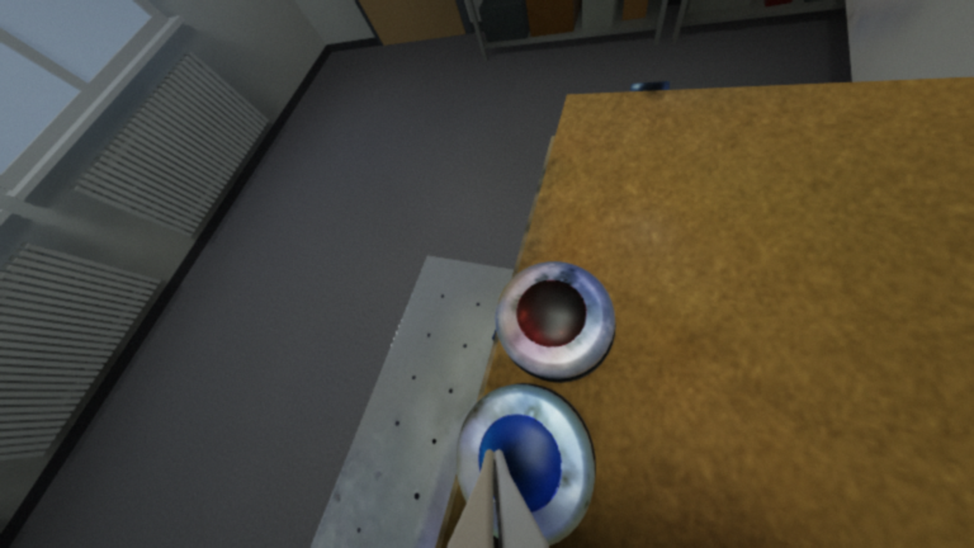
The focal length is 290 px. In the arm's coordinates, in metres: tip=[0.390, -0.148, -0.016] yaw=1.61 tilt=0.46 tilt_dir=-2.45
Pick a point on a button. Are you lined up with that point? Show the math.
Button: at (572, 438)
Where the gripper would land: (506, 459)
Offset right in the image ≈ 0.032 m
Offset up in the image ≈ 0.010 m
Image right, in the arm's axes = (cos(yaw), sin(yaw)) = (cos(1.61), sin(1.61)) = (-0.039, 0.999)
Image up, in the arm's axes = (-sin(yaw), cos(yaw)) = (-0.999, -0.039)
Move = offset right · image right + offset up · image up = 0.032 · (-0.039, 0.999) + 0.010 · (-0.999, -0.039) = (-0.011, 0.032) m
Target = tip + move = (0.390, -0.148) + (-0.011, 0.032) = (0.379, -0.116) m
Distance to move = √((-0.011)² + 0.032²) = 0.034 m
Lined up (within 0.02 m)? 0.034 ≥ 0.02, so no
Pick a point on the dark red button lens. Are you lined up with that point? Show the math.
Dark red button lens: at (553, 305)
Where the gripper would land: (506, 459)
Offset right in the image ≈ 0.029 m
Offset up in the image ≈ 0.075 m
Image right, in the arm's axes = (cos(yaw), sin(yaw)) = (cos(1.61), sin(1.61)) = (-0.039, 0.999)
Image up, in the arm's axes = (-sin(yaw), cos(yaw)) = (-0.999, -0.039)
Move = offset right · image right + offset up · image up = 0.029 · (-0.039, 0.999) + 0.075 · (-0.999, -0.039) = (-0.076, 0.026) m
Target = tip + move = (0.390, -0.148) + (-0.076, 0.026) = (0.314, -0.122) m
Distance to move = √((-0.076)² + 0.026²) = 0.080 m
Lined up (within 0.02 m)? 0.080 ≥ 0.02, so no
